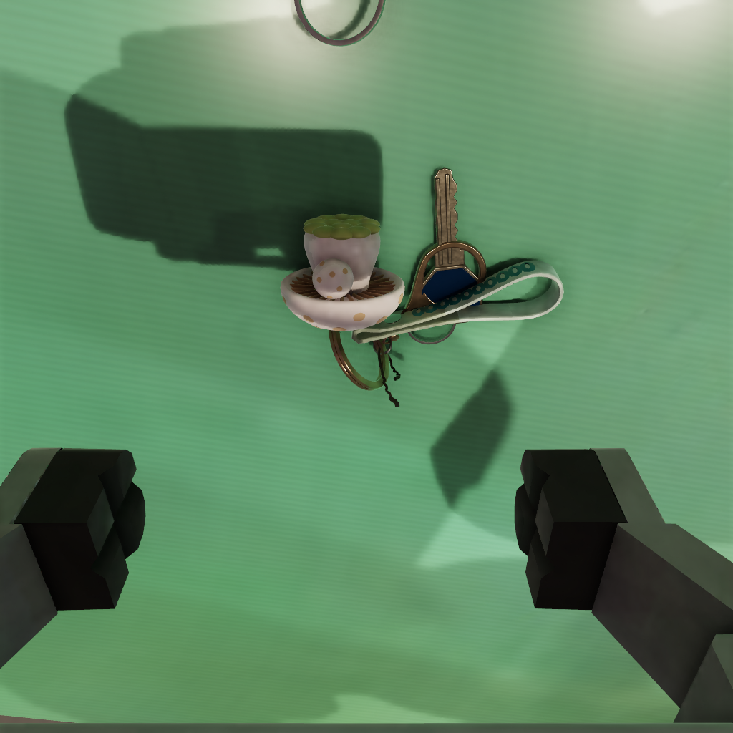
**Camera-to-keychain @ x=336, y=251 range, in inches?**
7.8 inches

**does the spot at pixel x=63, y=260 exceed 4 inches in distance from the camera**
Yep

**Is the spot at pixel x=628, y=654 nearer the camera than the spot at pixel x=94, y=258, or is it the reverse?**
The spot at pixel x=94, y=258

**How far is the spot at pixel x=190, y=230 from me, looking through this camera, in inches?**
8.9 inches

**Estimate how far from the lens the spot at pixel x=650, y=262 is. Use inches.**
9.2 inches

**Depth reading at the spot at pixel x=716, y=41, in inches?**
7.6 inches

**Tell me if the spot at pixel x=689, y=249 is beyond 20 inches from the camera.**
Nope

